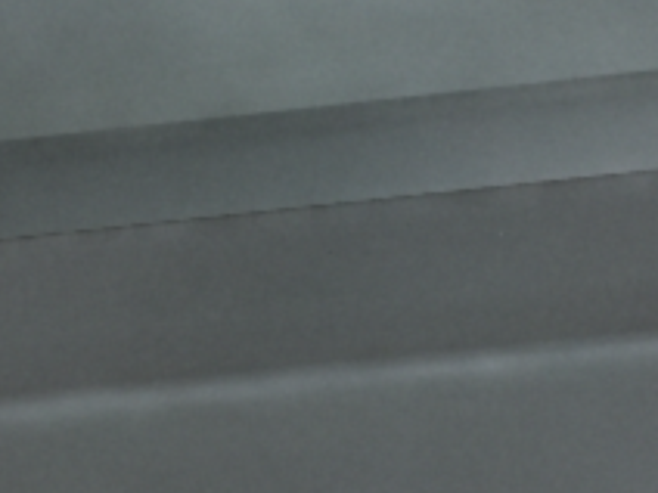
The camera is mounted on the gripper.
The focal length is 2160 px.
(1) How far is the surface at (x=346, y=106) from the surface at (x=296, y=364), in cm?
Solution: roughly 41.5 centimetres
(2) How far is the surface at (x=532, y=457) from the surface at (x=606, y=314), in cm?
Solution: roughly 0.6 centimetres
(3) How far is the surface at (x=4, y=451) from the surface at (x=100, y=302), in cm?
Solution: roughly 0.7 centimetres
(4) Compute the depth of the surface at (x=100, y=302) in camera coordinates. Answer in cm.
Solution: roughly 8.1 centimetres
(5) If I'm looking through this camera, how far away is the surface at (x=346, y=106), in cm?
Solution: roughly 49.0 centimetres
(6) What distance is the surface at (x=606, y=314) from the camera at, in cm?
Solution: roughly 7.7 centimetres
